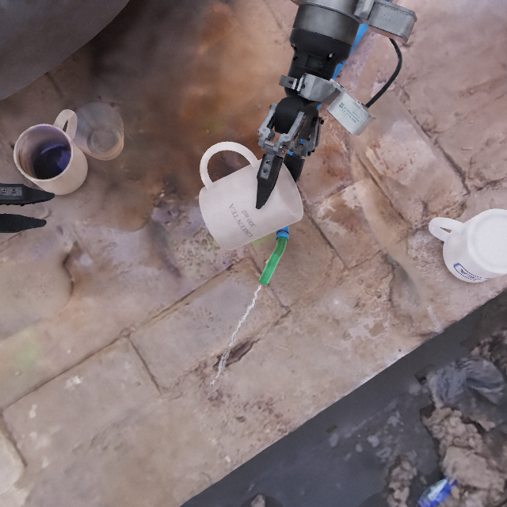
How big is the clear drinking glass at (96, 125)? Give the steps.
True size ~ 7.9 cm
Edges: (96, 102), (96, 158)
Apparent size = 158 - 102 = 56 px
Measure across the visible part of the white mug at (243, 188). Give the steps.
True size ~ 11.7 cm
Edges: (223, 141), (264, 235)
Apparent size = sqrt((264 - 223)**2 + (235 - 141)**2) = 103 px
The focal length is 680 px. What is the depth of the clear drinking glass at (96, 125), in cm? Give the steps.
Distance = focal length * true size / apparent size = 680 * 7.9 / 56 = 95.9 cm
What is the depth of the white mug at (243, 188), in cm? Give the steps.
Distance = focal length * true size / apparent size = 680 * 11.7 / 103 = 77.2 cm
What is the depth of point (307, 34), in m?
0.715
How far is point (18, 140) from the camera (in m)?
0.931
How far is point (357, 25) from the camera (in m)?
0.727
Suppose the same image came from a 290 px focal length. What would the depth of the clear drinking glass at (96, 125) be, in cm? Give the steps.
Distance = focal length * true size / apparent size = 290 * 7.9 / 56 = 40.9 cm
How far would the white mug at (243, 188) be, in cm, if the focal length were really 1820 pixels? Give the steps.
Distance = focal length * true size / apparent size = 1820 * 11.7 / 103 = 206.7 cm
